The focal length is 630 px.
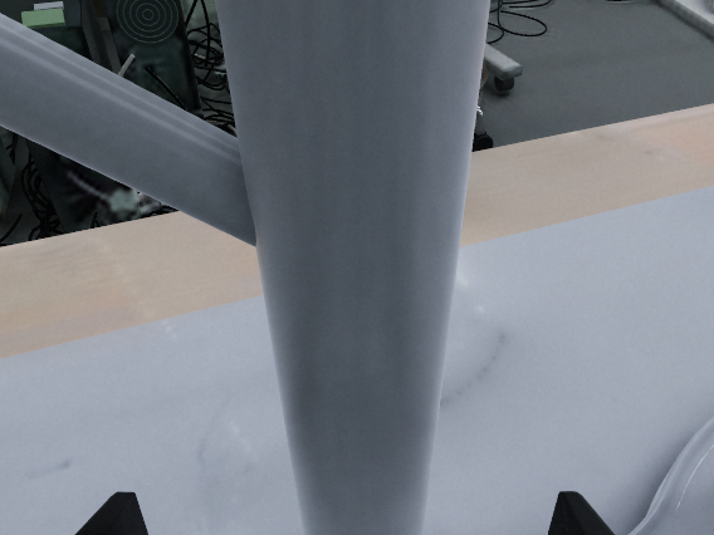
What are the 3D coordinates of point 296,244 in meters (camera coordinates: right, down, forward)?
(-0.005, -0.002, 0.050)

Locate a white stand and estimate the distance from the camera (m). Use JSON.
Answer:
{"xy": [355, 167], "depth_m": 0.043}

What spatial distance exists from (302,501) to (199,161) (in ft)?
0.175

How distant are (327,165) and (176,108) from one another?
0.017 metres

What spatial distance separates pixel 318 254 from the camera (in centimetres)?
5.0

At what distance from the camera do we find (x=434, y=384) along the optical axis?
67 mm

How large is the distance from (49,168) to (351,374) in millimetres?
1370

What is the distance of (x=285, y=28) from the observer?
3.7 centimetres

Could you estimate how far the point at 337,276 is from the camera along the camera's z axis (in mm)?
51

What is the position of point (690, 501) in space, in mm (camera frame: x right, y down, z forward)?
(88, 62, 167)

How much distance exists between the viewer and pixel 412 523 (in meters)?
0.087

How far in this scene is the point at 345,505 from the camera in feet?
0.257

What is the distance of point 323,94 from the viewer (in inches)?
1.57

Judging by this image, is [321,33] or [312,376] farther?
[312,376]

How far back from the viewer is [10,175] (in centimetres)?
154.6
